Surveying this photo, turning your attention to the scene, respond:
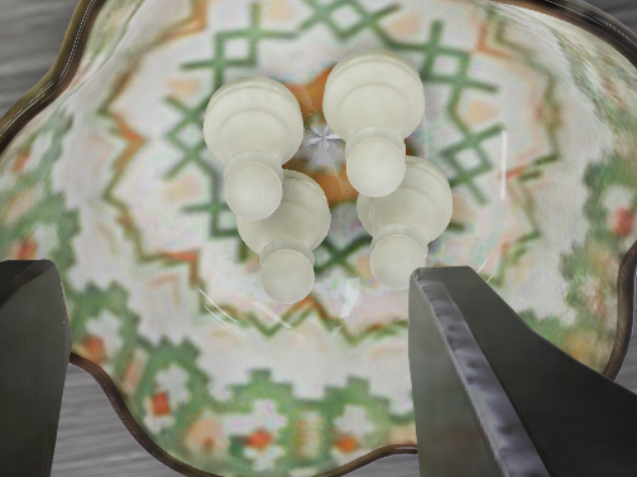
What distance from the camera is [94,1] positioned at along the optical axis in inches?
4.44

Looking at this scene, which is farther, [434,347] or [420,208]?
[420,208]

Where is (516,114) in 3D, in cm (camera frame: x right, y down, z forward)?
(3.1, -2.0, 15.4)

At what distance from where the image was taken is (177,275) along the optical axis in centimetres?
17.1

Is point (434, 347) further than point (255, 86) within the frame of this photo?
No

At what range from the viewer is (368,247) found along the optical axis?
0.572 ft

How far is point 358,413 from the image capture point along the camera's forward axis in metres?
0.169

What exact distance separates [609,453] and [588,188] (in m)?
0.085

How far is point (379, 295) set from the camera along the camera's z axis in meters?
0.177

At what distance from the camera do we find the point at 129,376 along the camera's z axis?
158 millimetres

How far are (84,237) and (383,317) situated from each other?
0.055 metres

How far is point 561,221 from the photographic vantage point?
6.11 inches

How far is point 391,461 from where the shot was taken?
0.223 meters

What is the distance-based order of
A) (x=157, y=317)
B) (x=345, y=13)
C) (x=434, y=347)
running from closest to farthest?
(x=434, y=347) → (x=345, y=13) → (x=157, y=317)

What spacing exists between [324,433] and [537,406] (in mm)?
98

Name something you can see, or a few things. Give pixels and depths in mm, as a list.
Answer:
- white chess pawn [370,129]: 140 mm

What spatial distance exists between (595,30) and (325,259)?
0.242ft

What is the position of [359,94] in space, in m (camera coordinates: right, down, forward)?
(0.006, -0.022, 0.146)
